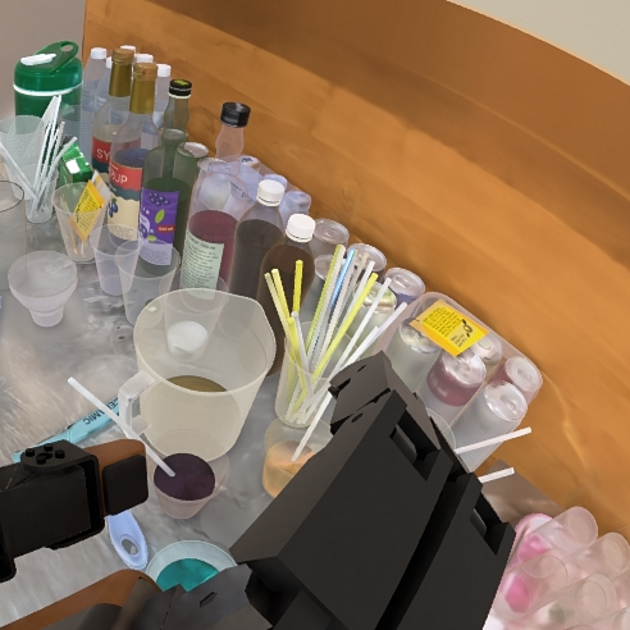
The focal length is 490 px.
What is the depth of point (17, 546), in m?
0.134
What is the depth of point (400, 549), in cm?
8.0
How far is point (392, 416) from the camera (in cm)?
10.2
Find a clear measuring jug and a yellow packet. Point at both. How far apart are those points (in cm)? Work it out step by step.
Clear measuring jug: pixel (232, 336), depth ~ 51.8 cm
Yellow packet: pixel (448, 336), depth ~ 48.8 cm
Difference in the image plane ~ 23.1 cm
Depth difference = 51.8 - 48.8 = 3.0 cm
Straight-line distance = sqrt(difference in the image plane**2 + depth difference**2) = sqrt(23.1**2 + 3.0**2) = 23.3 cm
